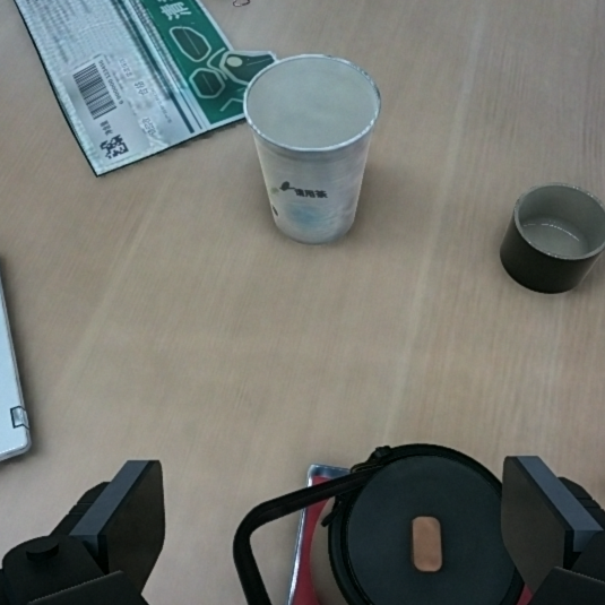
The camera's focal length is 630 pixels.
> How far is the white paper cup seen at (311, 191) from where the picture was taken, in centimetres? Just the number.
35
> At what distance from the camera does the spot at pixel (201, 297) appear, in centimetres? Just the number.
39
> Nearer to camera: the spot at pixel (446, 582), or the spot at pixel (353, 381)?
spot at pixel (446, 582)
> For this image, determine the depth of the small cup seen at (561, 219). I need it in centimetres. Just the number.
40
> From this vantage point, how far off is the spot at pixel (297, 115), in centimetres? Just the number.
39
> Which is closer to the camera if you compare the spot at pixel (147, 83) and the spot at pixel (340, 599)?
spot at pixel (340, 599)
